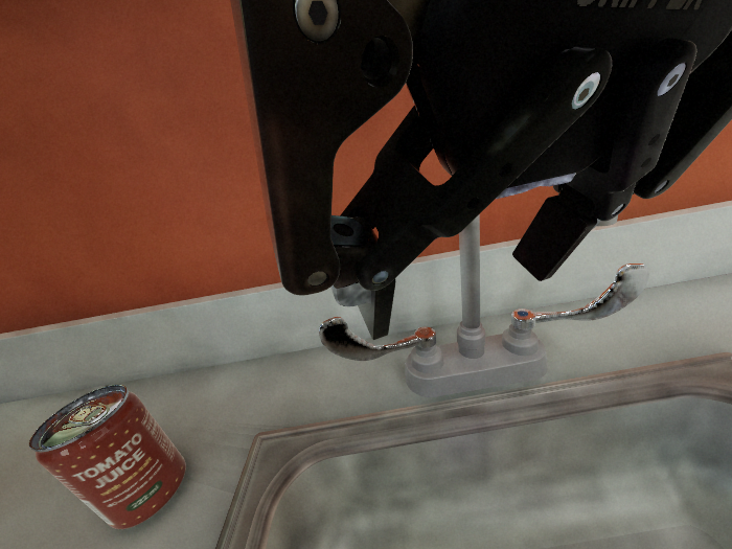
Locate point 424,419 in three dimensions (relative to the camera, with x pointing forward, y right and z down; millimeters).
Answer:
(253, 56, 140)

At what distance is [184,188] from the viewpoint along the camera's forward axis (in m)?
0.311

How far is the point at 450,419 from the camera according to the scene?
248 mm

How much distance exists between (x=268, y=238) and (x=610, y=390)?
1.296ft

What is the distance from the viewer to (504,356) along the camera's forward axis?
0.903 ft

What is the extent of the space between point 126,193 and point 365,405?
0.359 m

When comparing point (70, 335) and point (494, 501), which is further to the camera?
point (70, 335)

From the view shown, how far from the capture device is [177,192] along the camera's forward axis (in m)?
0.313

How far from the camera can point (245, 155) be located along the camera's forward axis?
11.79 inches

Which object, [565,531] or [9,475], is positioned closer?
[565,531]

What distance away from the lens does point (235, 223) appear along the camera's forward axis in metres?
0.329

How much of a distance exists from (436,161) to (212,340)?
0.375m

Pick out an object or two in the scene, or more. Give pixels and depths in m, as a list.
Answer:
- faucet handle (353, 344): 0.253 m
- faucet spout (472, 307): 0.260 m
- red can (129, 456): 0.201 m

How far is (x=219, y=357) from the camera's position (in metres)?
0.386

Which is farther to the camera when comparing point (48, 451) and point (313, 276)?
point (48, 451)

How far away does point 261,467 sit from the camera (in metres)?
0.241

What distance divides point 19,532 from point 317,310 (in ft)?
1.032

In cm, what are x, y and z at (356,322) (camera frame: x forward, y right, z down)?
(37.2, -1.4, 6.8)
